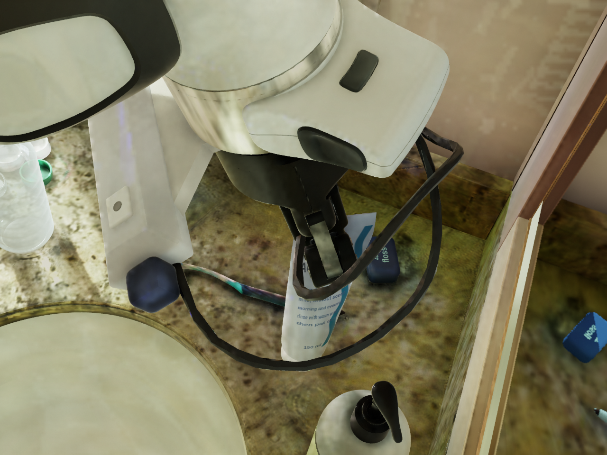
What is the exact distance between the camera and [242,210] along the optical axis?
2.492 feet

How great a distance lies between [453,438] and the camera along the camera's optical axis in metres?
0.537

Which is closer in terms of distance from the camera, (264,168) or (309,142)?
(309,142)

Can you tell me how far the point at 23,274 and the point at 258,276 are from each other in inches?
8.67

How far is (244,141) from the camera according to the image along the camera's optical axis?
1.094 ft

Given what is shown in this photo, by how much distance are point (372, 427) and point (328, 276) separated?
0.431 feet

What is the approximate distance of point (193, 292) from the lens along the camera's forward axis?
693 millimetres

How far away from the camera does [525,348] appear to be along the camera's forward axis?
1.540ft

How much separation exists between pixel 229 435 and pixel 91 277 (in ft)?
0.662

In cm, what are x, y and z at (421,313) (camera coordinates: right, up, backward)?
(11.5, -8.4, -71.0)

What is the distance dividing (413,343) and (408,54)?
0.418m

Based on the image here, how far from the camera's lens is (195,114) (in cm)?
33.0

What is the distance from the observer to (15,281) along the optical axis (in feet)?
2.222

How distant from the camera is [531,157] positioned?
26.06 inches

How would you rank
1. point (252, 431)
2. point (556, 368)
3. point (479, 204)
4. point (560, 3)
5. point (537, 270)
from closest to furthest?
point (556, 368)
point (537, 270)
point (560, 3)
point (252, 431)
point (479, 204)

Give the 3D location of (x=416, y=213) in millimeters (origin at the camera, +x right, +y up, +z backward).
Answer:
(121, 14, -782)

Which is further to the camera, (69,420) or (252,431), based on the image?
(69,420)
